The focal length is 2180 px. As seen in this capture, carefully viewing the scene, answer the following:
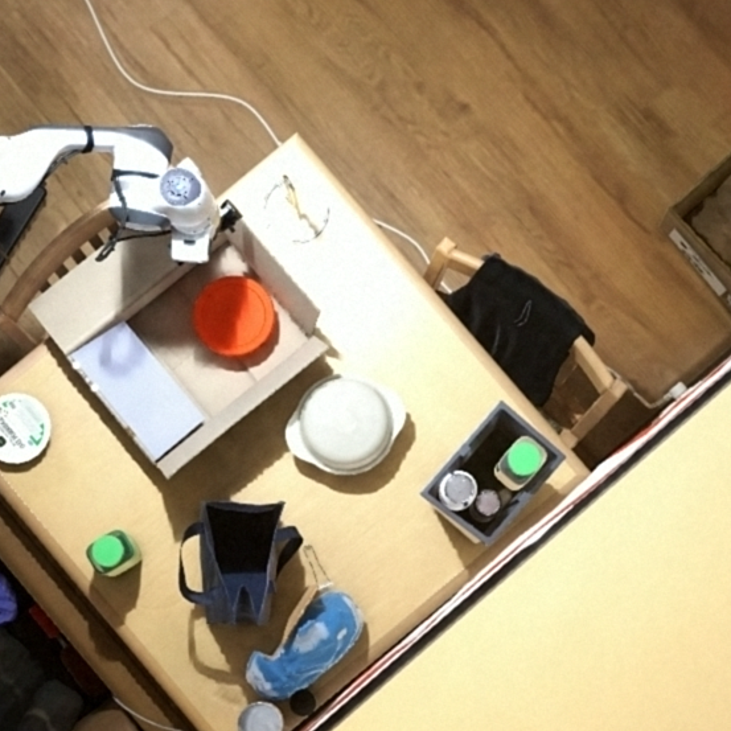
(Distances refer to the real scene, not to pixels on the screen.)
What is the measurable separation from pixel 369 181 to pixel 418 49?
0.34m

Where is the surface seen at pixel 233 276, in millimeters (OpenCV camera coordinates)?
(-258, -173, 4273)

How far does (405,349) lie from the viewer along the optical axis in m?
4.34

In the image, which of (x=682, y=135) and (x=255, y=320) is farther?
(x=682, y=135)

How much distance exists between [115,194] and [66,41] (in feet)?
4.97

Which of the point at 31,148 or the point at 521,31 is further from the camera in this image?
the point at 521,31

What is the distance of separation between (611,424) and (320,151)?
0.94m

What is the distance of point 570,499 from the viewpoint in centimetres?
331.7

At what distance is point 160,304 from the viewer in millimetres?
4345

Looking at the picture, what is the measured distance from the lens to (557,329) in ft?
13.90

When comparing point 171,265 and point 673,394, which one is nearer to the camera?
point 171,265

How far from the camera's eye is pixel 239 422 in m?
4.32

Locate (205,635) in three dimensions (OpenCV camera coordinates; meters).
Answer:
(-0.312, 0.526, 4.268)

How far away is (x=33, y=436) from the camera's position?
427.9cm

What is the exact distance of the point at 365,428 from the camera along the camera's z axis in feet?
13.72

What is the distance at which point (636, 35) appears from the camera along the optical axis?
5.21 m

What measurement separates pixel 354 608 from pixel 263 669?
0.686 feet

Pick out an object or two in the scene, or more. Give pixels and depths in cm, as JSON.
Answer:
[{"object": "snack jar", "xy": [257, 725], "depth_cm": 414.8}, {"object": "blue bag", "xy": [286, 673], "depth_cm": 413.0}, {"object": "dark navy bag", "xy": [235, 583], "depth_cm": 427.6}, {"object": "white lidded dish", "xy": [344, 424], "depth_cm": 418.0}, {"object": "orange round disc", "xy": [222, 304], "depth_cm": 426.7}]
